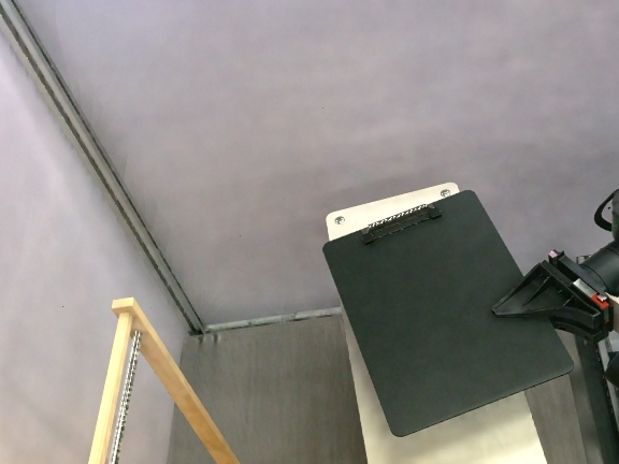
Prompt: Say the depth of the wooden clothes rack located at column 155, row 349.
A: 1.02 meters
B: 4.91 meters
C: 2.24 meters
Response: A

Prompt: Can you tell if the black clipboard located at column 440, row 342 is closer to the camera than the surface at column 261, row 347?
A: Yes
B: No
Response: A

Prompt: distance from camera to the surface at column 370, row 309?
A: 0.53 meters
B: 1.10 meters
Response: B

Prompt: How far is the surface at column 377, row 216 from me, looking through this camera?
A: 1.31 meters
B: 0.27 meters
C: 0.60 meters
D: 0.12 meters
Response: A

Prompt: Could you tell me how far apart the black clipboard located at column 440, row 342 and the wooden clothes rack located at column 155, row 349 really are?
A: 0.33 meters
B: 1.20 meters
C: 0.63 meters
D: 0.17 meters
Response: A

Prompt: Find the distance between the surface at column 19, row 49 and the camera.
A: 1.23 meters
B: 1.75 meters
C: 2.48 meters
D: 3.52 meters
Response: A

Prompt: In terms of distance to the camera, which is greater: the surface at column 393, row 310 or the surface at column 362, row 455?
A: the surface at column 393, row 310
B: the surface at column 362, row 455
Response: B

